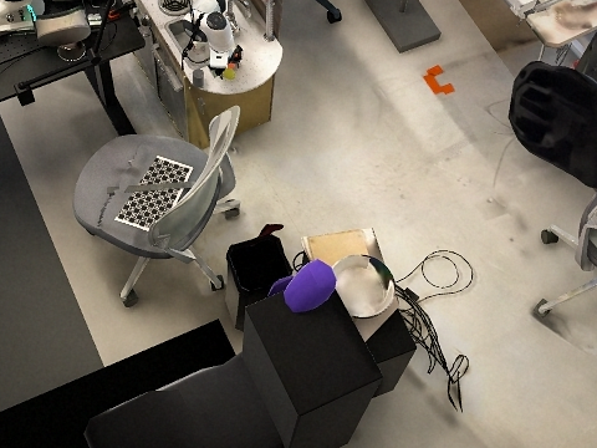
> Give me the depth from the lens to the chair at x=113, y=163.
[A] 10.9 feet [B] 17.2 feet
A
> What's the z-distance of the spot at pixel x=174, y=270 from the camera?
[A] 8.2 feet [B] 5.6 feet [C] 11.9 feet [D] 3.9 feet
C
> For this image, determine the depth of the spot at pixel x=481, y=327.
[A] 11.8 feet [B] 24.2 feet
A
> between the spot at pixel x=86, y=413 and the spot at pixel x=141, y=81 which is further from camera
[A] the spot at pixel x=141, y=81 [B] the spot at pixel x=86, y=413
A
